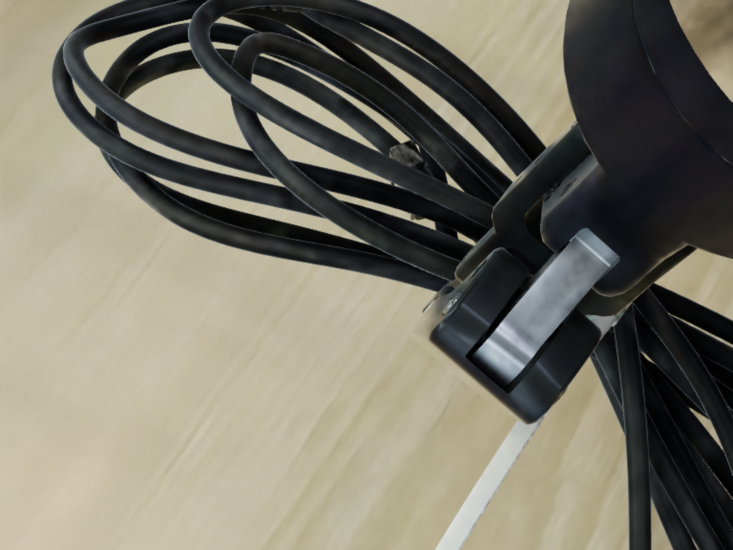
Q: How much distance separates the camera from the point at (599, 33)? Answer in centimetres. Round it. Don't use digits.
A: Thirty-two centimetres.
Q: camera to the point at (288, 175) distance pls
Answer in centimetres. Round it. Don't use digits.
A: Forty-three centimetres.
Q: Need to know the nearer one: the point at (404, 165) or the point at (86, 391).
A: The point at (404, 165).
Q: Along the viewing direction, how far away is the point at (431, 410)? Answer in centimetres. Round it. Don't use digits.
A: Fifty-five centimetres.
